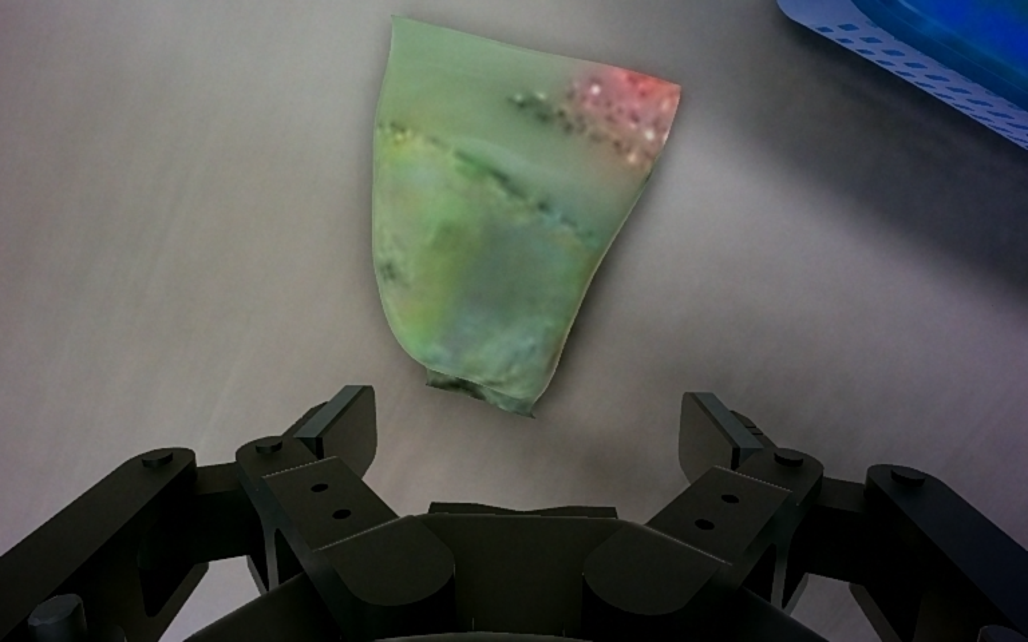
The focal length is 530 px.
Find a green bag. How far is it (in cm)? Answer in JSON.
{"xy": [490, 249], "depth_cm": 18.5}
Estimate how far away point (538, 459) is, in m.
0.224
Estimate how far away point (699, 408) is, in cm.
13.2
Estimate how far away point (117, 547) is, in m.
0.078
